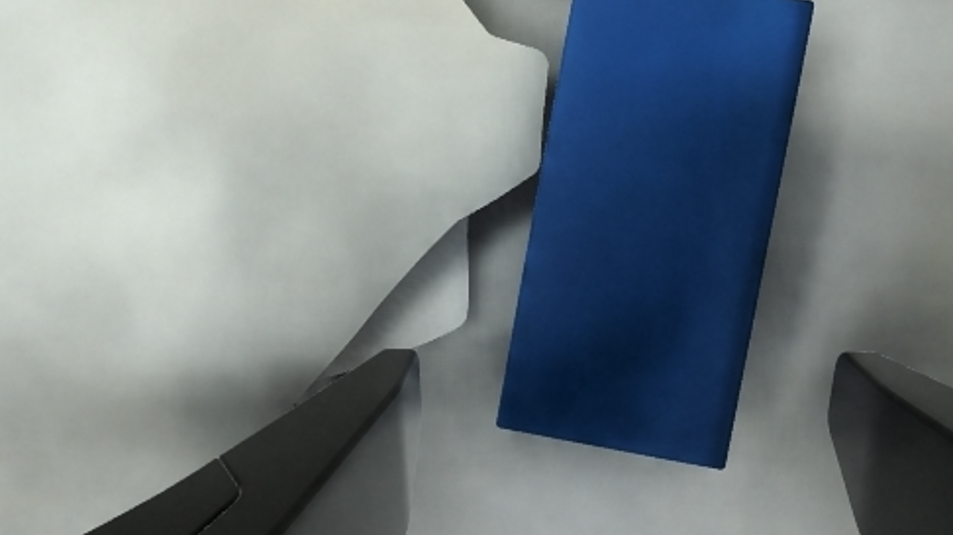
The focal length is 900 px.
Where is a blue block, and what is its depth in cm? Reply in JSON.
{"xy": [624, 338], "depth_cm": 11.4}
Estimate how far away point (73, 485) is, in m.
0.127
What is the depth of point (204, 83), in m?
0.114
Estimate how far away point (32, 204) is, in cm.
11.5
